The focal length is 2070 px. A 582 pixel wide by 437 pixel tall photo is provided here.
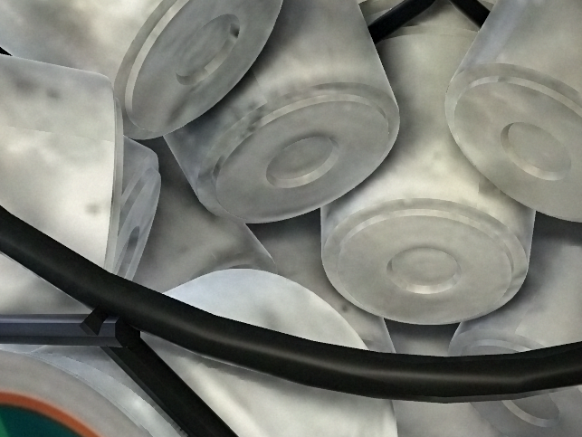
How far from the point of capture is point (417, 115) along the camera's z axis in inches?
14.09

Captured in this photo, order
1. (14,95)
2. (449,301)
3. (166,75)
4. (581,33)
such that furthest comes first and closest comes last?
(449,301) > (581,33) > (166,75) > (14,95)

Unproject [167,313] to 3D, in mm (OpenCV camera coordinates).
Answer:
(-12, 10, 211)

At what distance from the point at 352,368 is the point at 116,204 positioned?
0.068 metres

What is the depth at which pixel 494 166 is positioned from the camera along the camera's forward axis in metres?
0.348

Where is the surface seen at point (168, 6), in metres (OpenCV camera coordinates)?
(-0.017, -0.030, 0.293)

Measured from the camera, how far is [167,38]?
296 mm

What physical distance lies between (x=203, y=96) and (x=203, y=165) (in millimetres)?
18

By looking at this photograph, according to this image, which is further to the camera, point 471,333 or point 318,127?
point 471,333

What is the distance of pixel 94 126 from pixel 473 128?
0.096 m

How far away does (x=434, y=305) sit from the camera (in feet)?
1.208

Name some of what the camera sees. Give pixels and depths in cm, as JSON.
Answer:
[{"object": "black wire coffee pod rack", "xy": [113, 331], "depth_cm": 21.2}]

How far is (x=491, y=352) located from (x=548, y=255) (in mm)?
21

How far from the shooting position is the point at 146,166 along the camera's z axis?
12.33 inches

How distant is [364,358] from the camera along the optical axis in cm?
20.5

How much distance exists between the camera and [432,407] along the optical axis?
15.55 inches

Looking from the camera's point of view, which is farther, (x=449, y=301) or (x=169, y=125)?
(x=449, y=301)

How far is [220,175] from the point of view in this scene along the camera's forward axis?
0.333 meters
